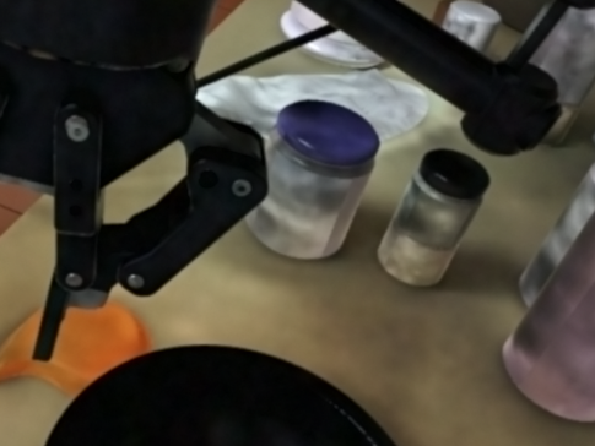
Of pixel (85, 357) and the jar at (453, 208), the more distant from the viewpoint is the jar at (453, 208).
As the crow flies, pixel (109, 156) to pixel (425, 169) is 36.8 centimeters.
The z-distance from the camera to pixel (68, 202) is 19.8 centimeters.
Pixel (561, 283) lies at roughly 48.7 centimeters from the camera.
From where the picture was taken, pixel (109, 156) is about 19.6 centimeters away.
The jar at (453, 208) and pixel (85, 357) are 27.3 centimeters apart.
